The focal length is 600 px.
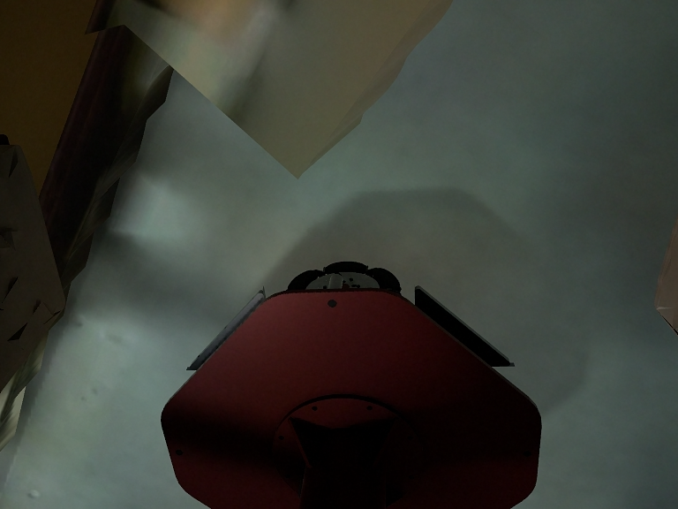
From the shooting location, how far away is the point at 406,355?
0.894 meters

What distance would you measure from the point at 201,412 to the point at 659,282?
3.209 ft

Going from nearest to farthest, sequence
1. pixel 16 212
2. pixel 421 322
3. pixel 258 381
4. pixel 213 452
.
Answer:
pixel 16 212
pixel 421 322
pixel 258 381
pixel 213 452

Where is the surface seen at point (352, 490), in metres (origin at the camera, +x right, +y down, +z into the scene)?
(0.019, 0.335, 0.847)

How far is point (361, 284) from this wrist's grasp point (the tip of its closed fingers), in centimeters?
93.1

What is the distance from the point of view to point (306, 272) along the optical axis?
1.047 m

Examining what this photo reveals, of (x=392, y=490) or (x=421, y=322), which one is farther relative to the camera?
(x=392, y=490)

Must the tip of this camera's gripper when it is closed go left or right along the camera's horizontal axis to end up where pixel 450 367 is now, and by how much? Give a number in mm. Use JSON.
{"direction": "right", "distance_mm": 166}

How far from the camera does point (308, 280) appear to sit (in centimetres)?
103.5

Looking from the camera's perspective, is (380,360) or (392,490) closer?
(380,360)

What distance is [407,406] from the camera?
0.939 meters

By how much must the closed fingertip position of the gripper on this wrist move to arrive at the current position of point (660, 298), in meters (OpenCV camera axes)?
(0.038, 0.009, 0.001)

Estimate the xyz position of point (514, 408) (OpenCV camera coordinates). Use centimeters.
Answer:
(27.1, 23.8, 92.2)

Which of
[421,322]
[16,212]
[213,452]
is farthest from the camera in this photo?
[213,452]

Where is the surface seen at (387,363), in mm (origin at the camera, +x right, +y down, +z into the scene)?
(74, 165, 904)

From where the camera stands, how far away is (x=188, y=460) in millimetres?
1034

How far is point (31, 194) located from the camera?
0.228ft

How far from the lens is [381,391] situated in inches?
36.56

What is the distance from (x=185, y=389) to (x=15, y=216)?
0.946 meters

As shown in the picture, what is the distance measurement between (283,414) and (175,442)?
0.674 feet

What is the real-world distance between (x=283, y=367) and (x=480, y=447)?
345 millimetres

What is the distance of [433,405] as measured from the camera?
93.2 cm

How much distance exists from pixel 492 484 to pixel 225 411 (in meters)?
0.460

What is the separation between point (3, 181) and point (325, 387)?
898 millimetres

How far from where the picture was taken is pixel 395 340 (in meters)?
0.884

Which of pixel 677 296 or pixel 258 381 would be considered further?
pixel 258 381
